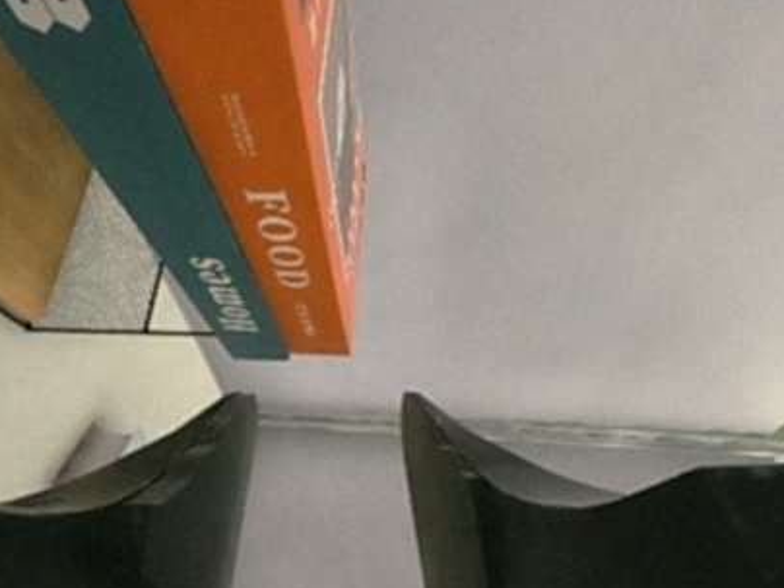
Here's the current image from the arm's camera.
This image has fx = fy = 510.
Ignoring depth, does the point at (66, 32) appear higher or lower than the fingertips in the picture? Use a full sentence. In the picture, the point at (66, 32) appears higher than the fingertips.
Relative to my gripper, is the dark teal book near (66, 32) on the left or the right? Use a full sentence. With respect to the fingers, the dark teal book near (66, 32) is located on the left.
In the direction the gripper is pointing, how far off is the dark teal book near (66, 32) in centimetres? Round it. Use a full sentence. Along the tool axis, the dark teal book near (66, 32) sits beyond the tool tip by 7 cm.
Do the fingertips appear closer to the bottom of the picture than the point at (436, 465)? No.
